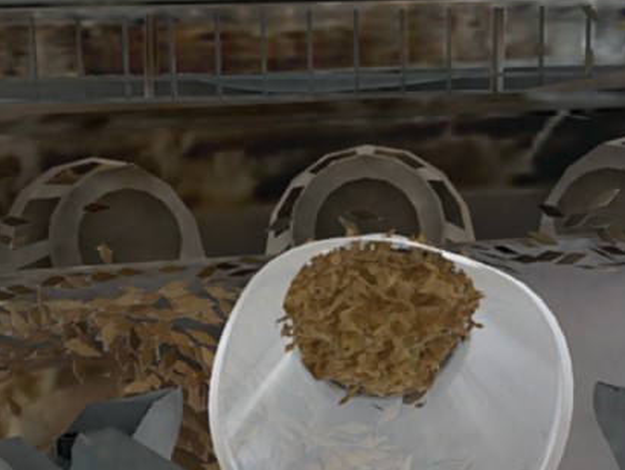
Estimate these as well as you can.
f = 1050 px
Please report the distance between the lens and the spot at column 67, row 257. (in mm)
About 398 mm
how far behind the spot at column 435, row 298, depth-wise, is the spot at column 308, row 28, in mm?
About 129 mm
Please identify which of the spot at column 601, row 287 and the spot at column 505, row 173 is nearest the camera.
The spot at column 601, row 287
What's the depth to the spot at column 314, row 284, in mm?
About 267 mm
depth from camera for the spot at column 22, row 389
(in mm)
About 287 mm
